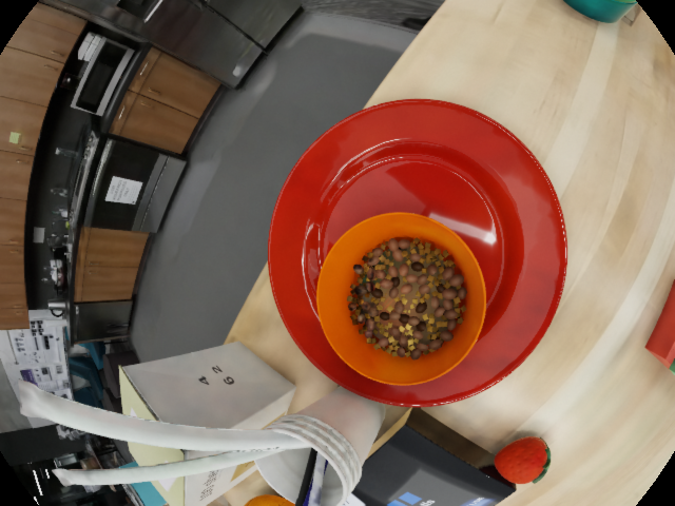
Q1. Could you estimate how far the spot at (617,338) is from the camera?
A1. Close to 131 mm.

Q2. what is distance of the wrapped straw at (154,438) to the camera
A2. 96 mm or so.

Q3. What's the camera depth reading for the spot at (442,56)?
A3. Maybe 205 mm.

